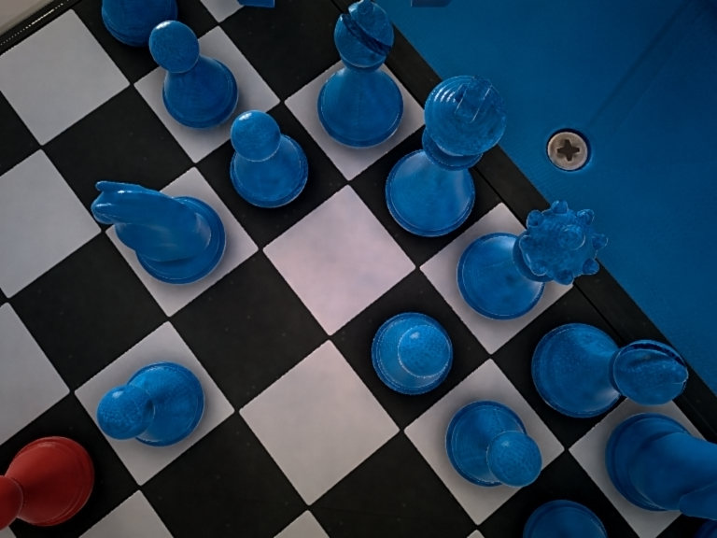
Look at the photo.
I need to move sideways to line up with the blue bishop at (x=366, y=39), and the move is 10 millimeters to the right.
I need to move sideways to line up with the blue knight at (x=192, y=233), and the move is 18 millimeters to the left.
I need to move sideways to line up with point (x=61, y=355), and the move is 46 millimeters to the left.
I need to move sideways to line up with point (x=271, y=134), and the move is 5 millimeters to the left.
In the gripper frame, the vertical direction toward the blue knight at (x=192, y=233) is down.
